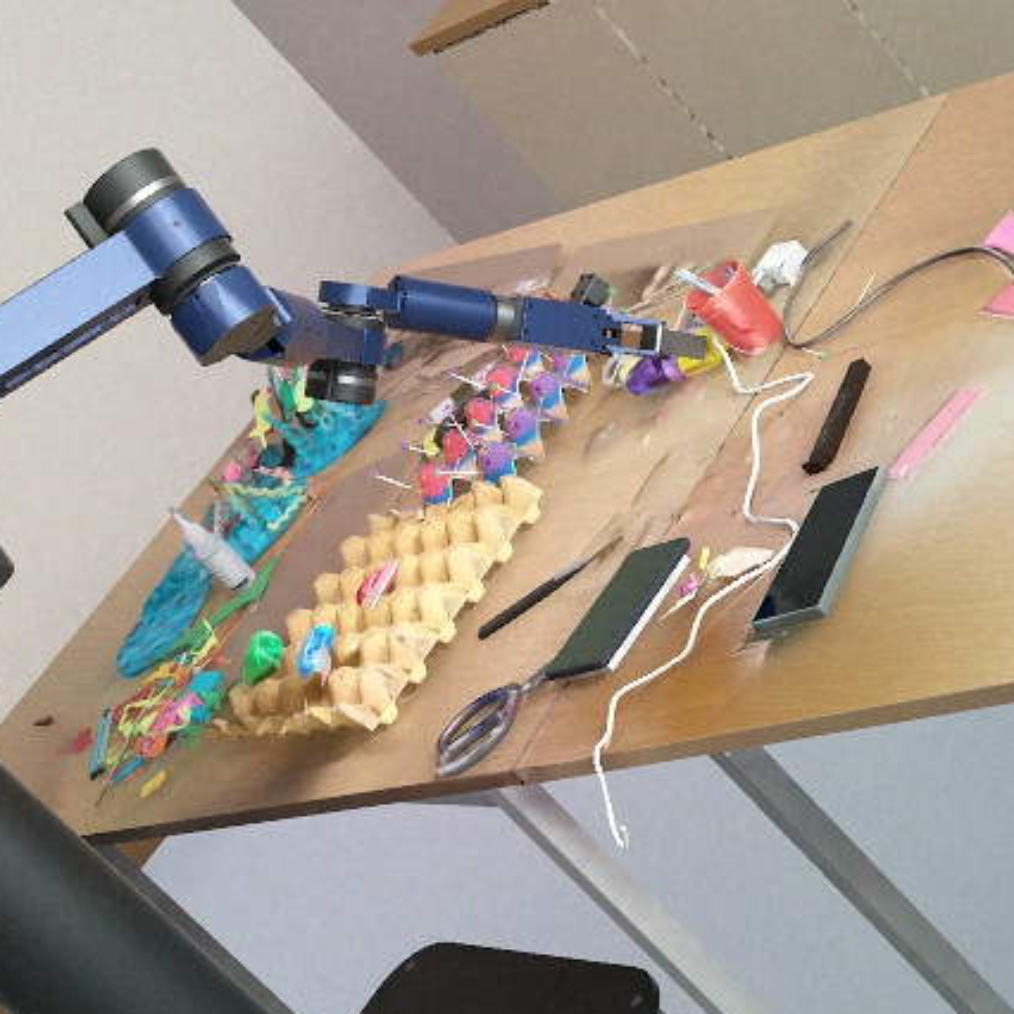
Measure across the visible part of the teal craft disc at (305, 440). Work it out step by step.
Physical span ≈ 12.1 cm
Edge pixels: (254, 420), (349, 458)
Span in the image = √((349 - 254)² + (458 - 420)²) = 102 px
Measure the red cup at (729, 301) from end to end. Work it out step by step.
Physical span ≈ 9.1 cm
Edge pixels: (704, 276), (773, 345)
Span in the image = √((773 - 704)² + (345 - 276)²) = 98 px
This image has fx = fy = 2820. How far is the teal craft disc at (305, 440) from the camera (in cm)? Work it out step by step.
Distance = focal length × physical span / span in the image = 2820 × 12.1 / 102 = 334.5 cm
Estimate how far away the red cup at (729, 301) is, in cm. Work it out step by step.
Distance = focal length × physical span / span in the image = 2820 × 9.1 / 98 = 261.9 cm
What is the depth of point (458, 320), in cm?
246.7
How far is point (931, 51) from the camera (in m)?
3.238
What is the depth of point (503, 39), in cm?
377.9
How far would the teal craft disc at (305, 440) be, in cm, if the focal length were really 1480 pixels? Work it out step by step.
Distance = focal length × physical span / span in the image = 1480 × 12.1 / 102 = 175.6 cm
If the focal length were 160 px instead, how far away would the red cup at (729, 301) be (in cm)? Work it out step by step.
Distance = focal length × physical span / span in the image = 160 × 9.1 / 98 = 14.9 cm
